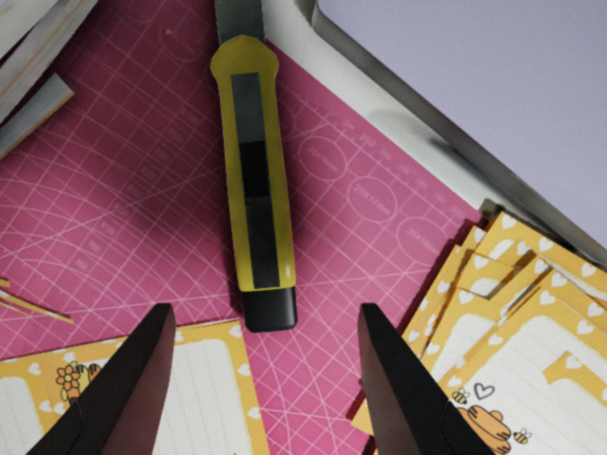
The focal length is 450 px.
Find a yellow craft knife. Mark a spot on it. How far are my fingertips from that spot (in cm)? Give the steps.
Where the fingertips would meet: at (266, 314), depth ≈ 12.7 cm
Yellow craft knife: at (259, 212), depth ≈ 18.4 cm
Forward = object depth − fingertip depth = 18.4 − 12.7 = 5.7 cm
Right of the fingertips ≈ -0.4 cm
Down from the fingertips ≈ -3.0 cm
Distance = √(forward² + right² + down²) = √(5.7² + (-0.4)² + (-3.0)²) = 6.5 cm
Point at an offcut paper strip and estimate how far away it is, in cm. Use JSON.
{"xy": [3, 102], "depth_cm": 18.2}
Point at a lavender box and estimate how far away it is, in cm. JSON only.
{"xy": [413, 105], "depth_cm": 18.2}
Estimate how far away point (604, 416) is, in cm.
19.0
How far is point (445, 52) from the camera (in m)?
0.16
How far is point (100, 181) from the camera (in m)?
0.20
